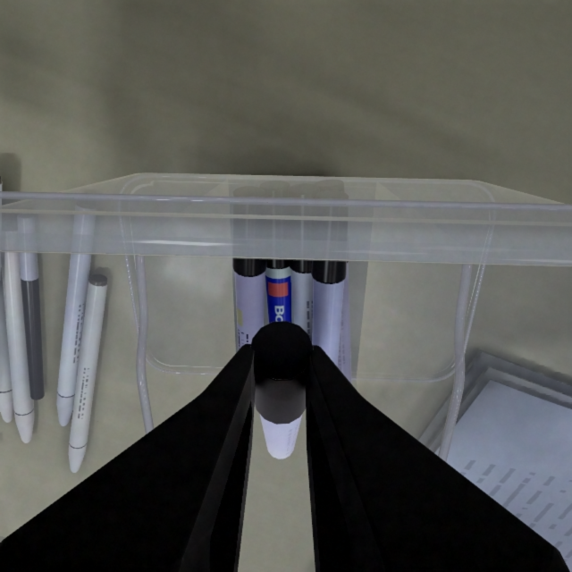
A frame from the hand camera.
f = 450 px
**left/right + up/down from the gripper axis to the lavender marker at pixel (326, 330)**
2.3 centimeters to the right, 6.6 centimeters down.

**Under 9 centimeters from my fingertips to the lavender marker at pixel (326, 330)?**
No.

